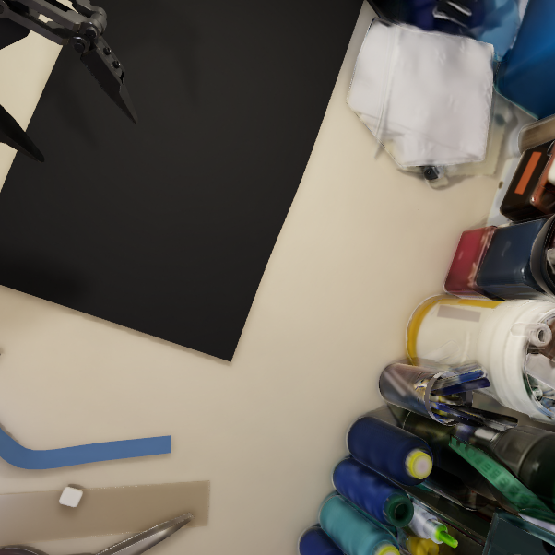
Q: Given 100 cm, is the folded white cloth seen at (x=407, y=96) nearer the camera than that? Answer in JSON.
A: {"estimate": true}
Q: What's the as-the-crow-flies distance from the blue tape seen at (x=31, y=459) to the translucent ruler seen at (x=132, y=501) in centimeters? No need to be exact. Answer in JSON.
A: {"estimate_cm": 10}
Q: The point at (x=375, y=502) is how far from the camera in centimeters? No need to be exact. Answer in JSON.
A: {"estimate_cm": 48}
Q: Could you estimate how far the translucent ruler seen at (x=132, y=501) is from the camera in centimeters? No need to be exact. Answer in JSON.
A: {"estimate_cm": 49}
